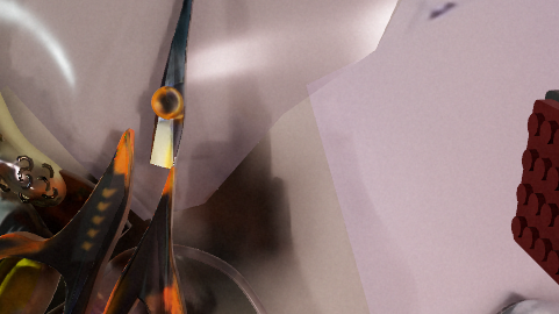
The up/down move of the end effector in its own frame that lines it up with the orange scissors at x=140, y=275 is 2.7 inches down.
The orange scissors at x=140, y=275 lies ahead of the gripper tips, along the gripper axis, by 3.4 inches.
The distance separating the spot at x=471, y=87 from the fingertips is 6.1 inches.
The TCP must translate sideways to align with the orange scissors at x=140, y=275, by 1.0 inches left.
The straight-line distance between the gripper tips and the spot at x=423, y=264 is 6.3 inches.
